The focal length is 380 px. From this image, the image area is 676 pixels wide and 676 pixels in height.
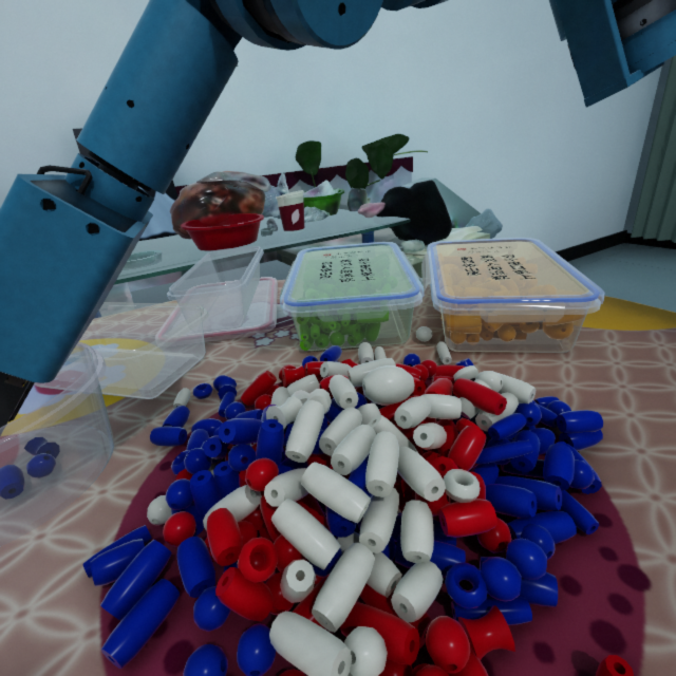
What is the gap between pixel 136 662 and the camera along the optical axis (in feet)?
0.539

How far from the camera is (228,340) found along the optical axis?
0.452 meters

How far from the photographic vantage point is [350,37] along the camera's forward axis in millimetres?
172

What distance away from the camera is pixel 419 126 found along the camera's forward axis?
154.2cm

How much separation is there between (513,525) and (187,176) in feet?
4.227

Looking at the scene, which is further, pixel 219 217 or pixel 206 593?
pixel 219 217

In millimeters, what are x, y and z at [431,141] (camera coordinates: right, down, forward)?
(390, -822, 1594)

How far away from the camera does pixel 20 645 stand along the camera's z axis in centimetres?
17.4

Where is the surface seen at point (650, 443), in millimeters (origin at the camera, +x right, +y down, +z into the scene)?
(206, 69, 252)

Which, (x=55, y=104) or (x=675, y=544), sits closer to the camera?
(x=675, y=544)

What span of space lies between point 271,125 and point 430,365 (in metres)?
1.217

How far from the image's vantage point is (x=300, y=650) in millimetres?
137

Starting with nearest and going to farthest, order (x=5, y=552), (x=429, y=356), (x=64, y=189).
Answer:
(x=64, y=189) < (x=5, y=552) < (x=429, y=356)

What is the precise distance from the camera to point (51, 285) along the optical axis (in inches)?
6.60

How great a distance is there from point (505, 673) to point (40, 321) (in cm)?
24.4

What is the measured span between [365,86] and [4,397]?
1518 millimetres

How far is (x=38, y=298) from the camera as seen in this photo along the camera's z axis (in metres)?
0.168
